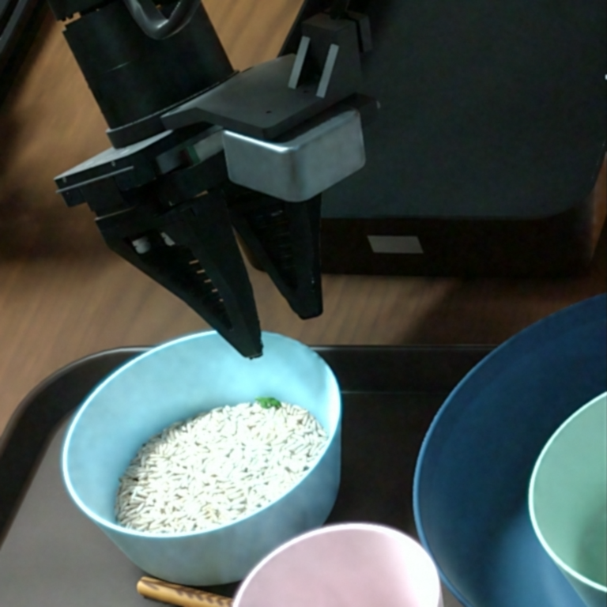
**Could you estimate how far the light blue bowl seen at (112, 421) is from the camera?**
Roughly 98.4 centimetres

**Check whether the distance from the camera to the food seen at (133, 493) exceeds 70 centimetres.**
Yep

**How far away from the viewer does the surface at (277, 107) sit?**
Roughly 87.5 centimetres

